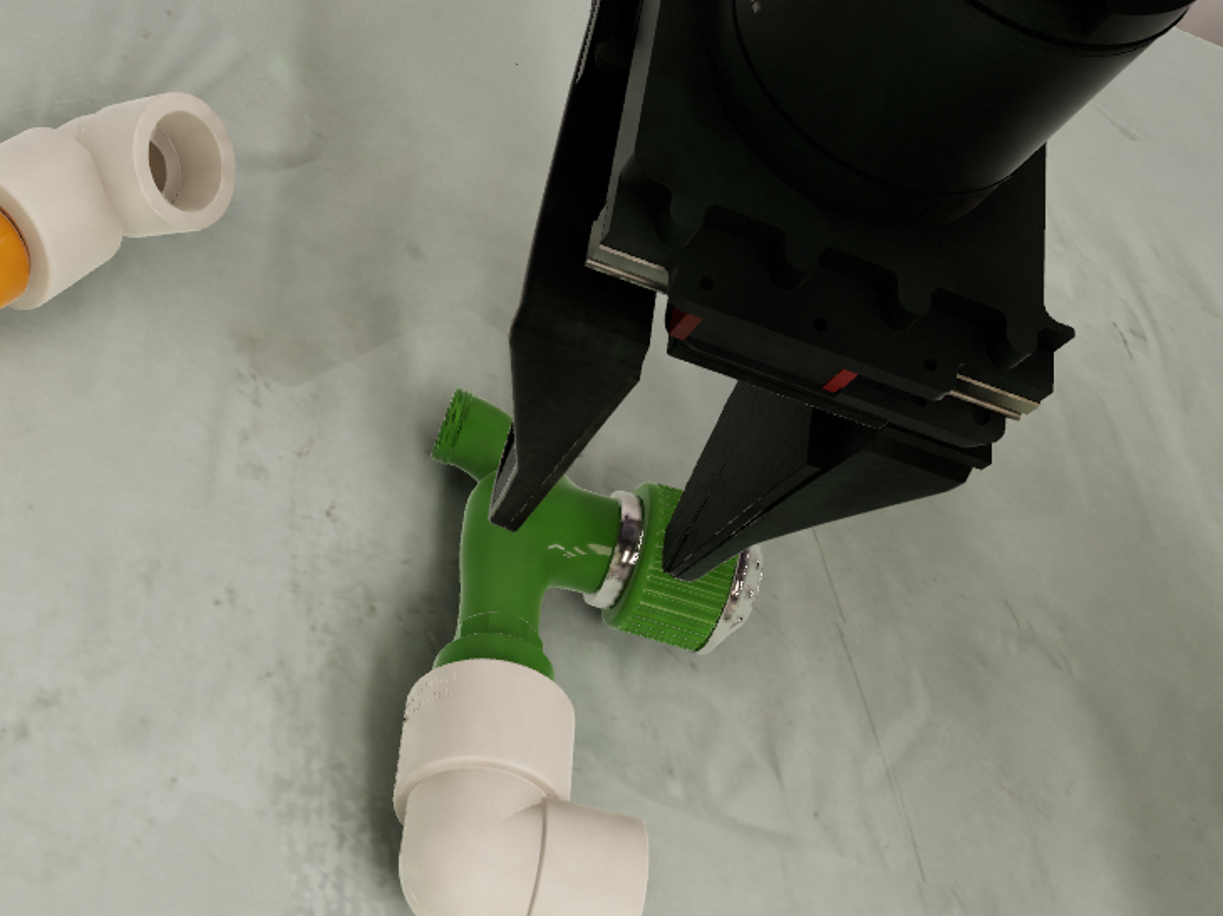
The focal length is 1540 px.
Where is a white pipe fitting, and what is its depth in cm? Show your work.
Pixel: (565, 911)
Endpoints: (394, 798), (646, 834)
Size in pixels = √((646 − 394)² + (834 − 798)²) = 255 px
Real size ≈ 5.1 cm
Distance = focal length × real size ÷ size in pixels = 1540 × 5.1 ÷ 255 = 30.8 cm
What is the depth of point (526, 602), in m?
0.347
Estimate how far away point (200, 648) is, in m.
0.333
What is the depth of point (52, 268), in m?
0.351
